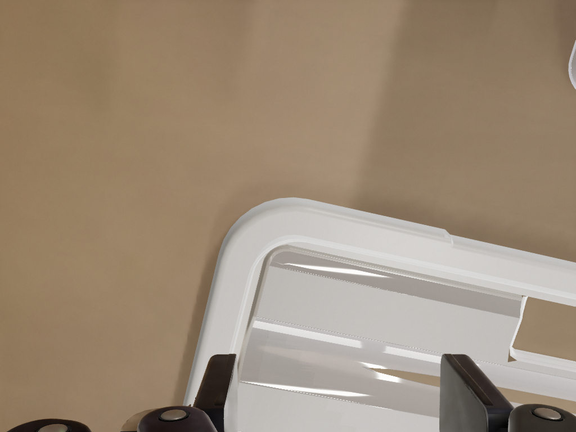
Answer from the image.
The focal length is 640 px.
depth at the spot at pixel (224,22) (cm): 27.6
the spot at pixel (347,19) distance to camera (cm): 28.0
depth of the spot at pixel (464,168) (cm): 30.1
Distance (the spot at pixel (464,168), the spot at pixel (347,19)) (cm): 8.8
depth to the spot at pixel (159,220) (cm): 29.5
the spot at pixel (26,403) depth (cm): 31.1
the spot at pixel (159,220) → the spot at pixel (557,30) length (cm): 19.9
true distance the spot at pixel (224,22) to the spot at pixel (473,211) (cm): 14.5
